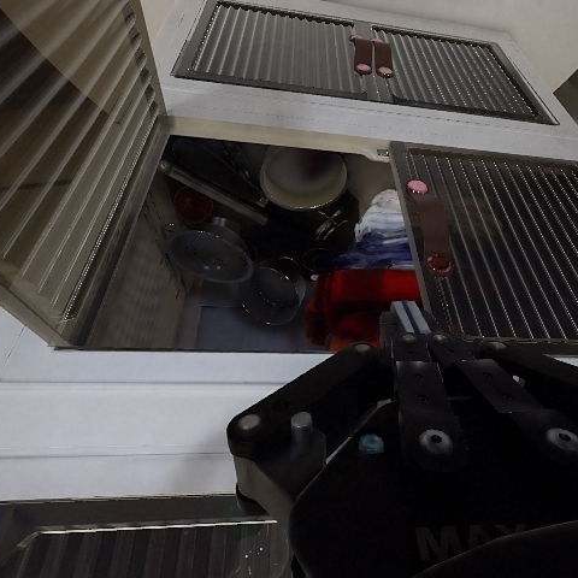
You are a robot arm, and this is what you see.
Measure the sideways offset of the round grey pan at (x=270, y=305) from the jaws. Left: 118 mm
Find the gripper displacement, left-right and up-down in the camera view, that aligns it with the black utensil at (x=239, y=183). Left: 126 mm, then up: 60 mm
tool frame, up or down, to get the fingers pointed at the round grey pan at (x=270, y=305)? Down
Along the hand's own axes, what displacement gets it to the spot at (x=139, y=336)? Left: 227 mm, then down: 86 mm, then forward: 150 mm
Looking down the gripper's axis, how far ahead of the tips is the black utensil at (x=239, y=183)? 201 mm
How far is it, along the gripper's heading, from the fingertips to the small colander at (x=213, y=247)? 262 mm
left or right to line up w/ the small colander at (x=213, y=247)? Left
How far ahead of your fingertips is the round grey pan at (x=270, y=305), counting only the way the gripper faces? 292 mm
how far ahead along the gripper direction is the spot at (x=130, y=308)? 140 mm
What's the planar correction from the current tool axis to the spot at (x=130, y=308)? Left: 224 mm, then down: 52 mm
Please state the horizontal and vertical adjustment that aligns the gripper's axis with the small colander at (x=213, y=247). Left: 180 mm, then down: 19 mm
